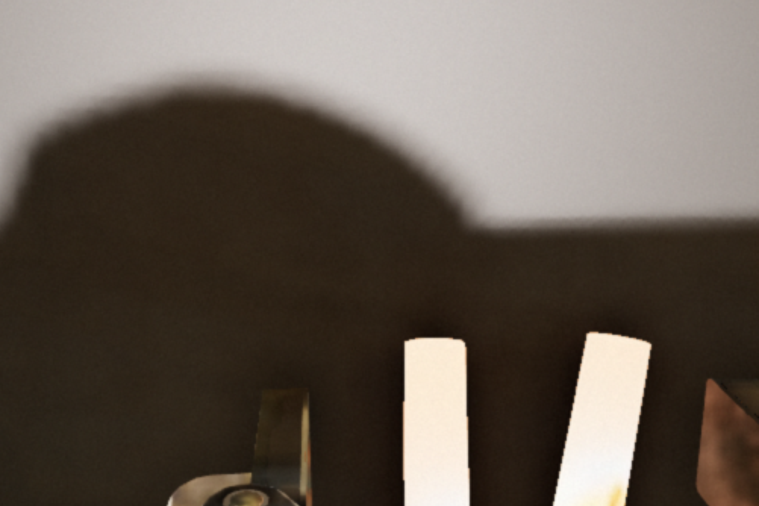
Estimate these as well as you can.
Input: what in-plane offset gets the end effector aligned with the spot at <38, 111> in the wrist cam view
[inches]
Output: left 3.6 in and up 2.0 in
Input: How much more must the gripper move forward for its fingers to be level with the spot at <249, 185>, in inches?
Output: 1.1 in
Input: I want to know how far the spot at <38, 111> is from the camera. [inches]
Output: 7.3 in
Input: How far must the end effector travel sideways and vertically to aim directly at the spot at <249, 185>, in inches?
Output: left 1.9 in and up 1.5 in
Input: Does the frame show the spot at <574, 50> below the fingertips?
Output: no
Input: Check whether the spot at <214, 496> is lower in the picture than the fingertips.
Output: yes
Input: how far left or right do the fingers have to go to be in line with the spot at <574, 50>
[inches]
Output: right 0.7 in
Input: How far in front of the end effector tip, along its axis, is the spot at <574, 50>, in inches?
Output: 1.3 in
